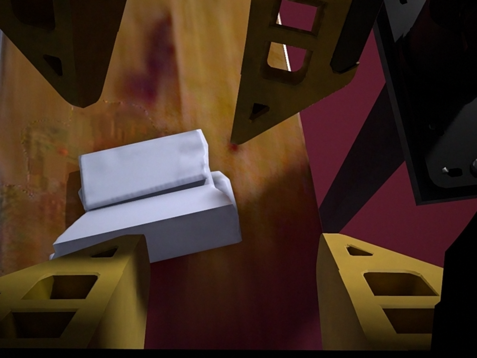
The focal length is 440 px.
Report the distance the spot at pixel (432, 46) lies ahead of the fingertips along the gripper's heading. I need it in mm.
I'd say 204 mm.
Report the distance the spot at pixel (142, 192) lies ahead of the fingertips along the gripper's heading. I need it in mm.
I'd say 173 mm.
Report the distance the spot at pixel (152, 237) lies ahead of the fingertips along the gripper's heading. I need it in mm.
I'd say 132 mm.
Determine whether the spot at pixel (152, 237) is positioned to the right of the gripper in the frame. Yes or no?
no
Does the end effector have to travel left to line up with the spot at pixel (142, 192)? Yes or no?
yes
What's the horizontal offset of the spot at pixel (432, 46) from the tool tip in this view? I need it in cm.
Just about 12.7 cm to the right.
